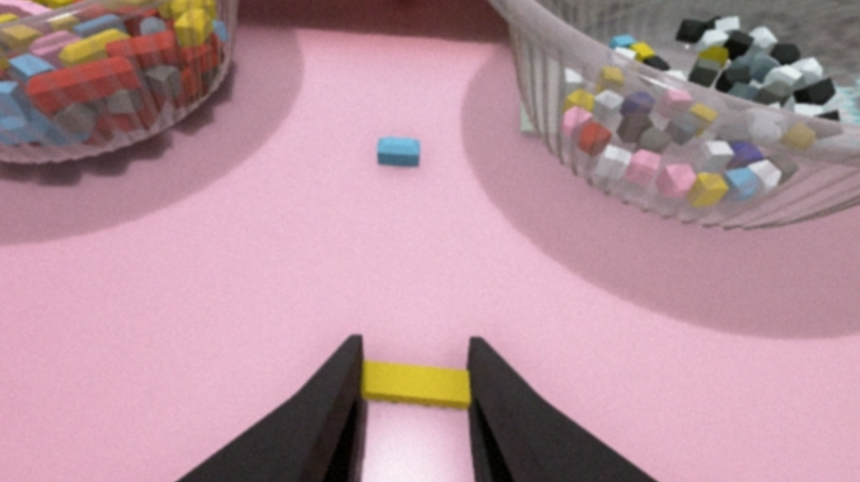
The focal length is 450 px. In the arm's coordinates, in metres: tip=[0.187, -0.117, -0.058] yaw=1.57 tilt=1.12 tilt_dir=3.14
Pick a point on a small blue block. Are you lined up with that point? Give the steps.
Small blue block: at (396, 157)
Spot straight below the gripper: (414, 363)
Error right in the image ~ -0.006 m
Error up in the image ~ 0.073 m
Image right, in the arm's axes = (cos(yaw), sin(yaw)) = (cos(1.57), sin(1.57)) = (0.001, 1.000)
Image up, in the arm's axes = (-sin(yaw), cos(yaw)) = (-1.000, 0.001)
Move = error right * image right + error up * image up = -0.006 * (0.001, 1.000) + 0.073 * (-1.000, 0.001) = (-0.073, -0.006) m
Goal = tip + move = (0.187, -0.117) + (-0.073, -0.006) = (0.114, -0.123) m
Distance to move = sqrt((-0.073)**2 + (-0.006)**2) = 0.073 m
Lined up (within 0.02 m)? 0.073 >= 0.02, so no
